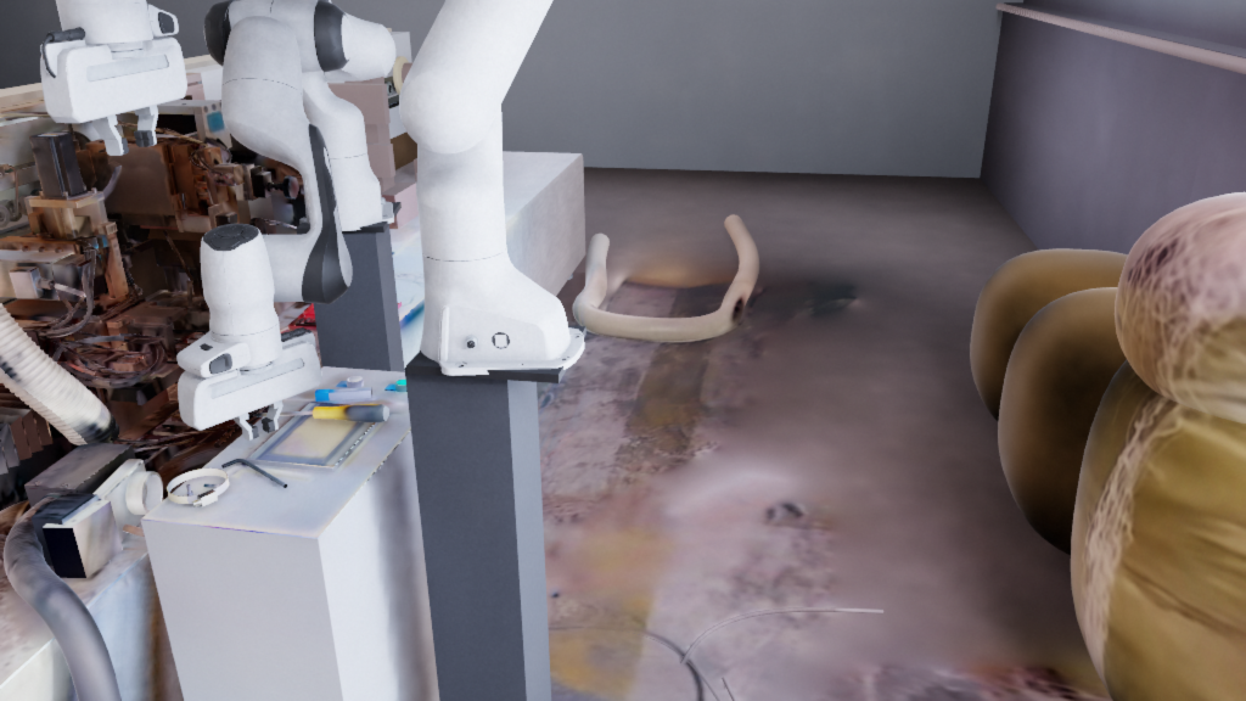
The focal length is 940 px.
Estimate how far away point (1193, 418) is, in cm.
160.3
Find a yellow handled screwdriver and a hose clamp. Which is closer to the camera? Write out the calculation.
Yellow handled screwdriver: at (375, 415), depth ≈ 147.9 cm
Hose clamp: at (209, 495), depth ≈ 128.5 cm
Depths: 128.5 < 147.9
Closer to the camera: hose clamp
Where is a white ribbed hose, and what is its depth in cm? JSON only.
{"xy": [61, 391], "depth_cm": 160.0}
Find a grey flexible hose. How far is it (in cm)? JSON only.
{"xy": [29, 581], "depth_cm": 134.2}
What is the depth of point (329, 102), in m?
1.781
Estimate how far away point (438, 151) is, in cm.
107.9
